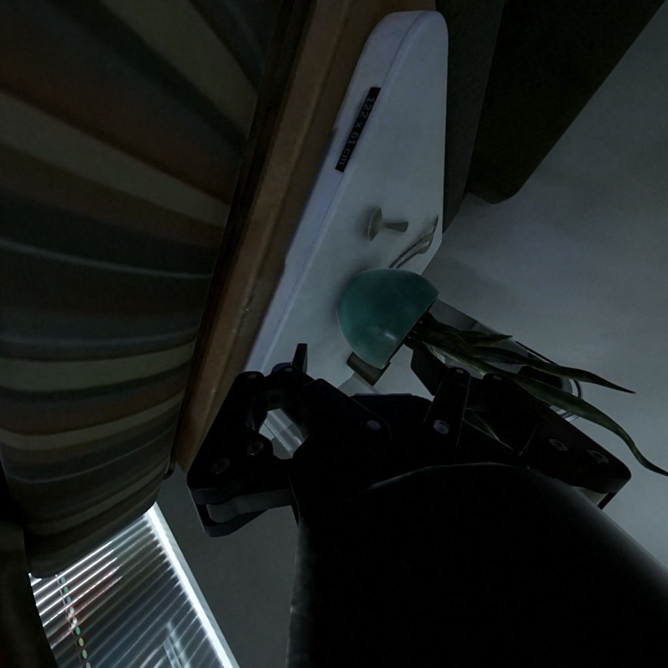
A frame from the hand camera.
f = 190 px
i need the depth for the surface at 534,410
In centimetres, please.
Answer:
That's 8.6 cm.
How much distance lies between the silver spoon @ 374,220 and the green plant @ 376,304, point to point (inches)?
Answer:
Estimated: 3.8 in.
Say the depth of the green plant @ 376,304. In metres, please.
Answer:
Looks like 0.227 m.
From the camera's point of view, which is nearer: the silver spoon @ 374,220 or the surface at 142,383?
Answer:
The surface at 142,383 is in front.
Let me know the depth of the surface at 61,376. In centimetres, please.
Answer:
It's roughly 13.1 cm from the lens.
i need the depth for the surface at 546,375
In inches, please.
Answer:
The surface at 546,375 sits about 13.5 in away.
